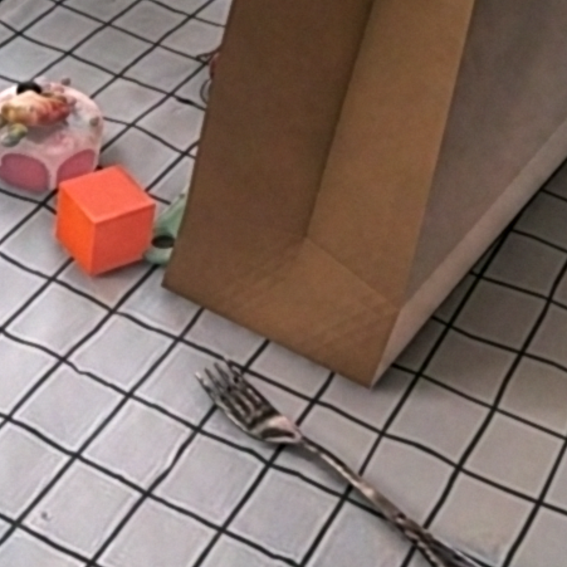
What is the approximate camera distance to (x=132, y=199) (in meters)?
0.729

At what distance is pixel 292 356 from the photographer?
70.8cm

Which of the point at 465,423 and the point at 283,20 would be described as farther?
the point at 465,423

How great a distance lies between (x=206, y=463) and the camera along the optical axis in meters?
0.646

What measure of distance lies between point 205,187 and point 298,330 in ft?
0.282

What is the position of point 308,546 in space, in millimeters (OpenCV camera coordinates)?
(11, 115, 617)

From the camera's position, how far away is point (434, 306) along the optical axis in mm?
739

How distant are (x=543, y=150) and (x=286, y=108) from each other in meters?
0.203

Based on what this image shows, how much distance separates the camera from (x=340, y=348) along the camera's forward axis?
2.274ft

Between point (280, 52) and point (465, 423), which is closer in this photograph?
point (280, 52)

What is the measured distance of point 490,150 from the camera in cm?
67.4

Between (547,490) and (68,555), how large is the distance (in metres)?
0.226

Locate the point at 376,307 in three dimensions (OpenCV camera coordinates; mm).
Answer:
(44, 11, 668)

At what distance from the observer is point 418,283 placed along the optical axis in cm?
66.3

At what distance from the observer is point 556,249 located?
31.88 inches

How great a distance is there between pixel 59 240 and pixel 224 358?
0.416 feet
